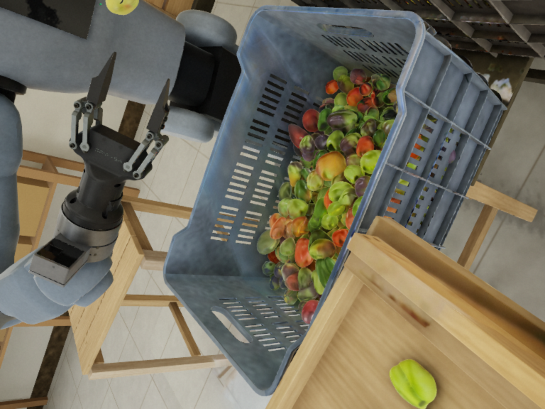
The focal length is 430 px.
Query: Which is further into the scene, the lime green pepper at pixel x=421, y=380 or the blue crate at pixel x=192, y=260?
Result: The blue crate
Query: The spot at pixel x=20, y=41 vs the yellow-orange pepper at pixel x=333, y=163: is the first one farther from the camera?
Result: No
Query: Which object lies further away from the lens, the spot at pixel x=537, y=293 or the spot at pixel x=397, y=215?
Result: The spot at pixel x=537, y=293
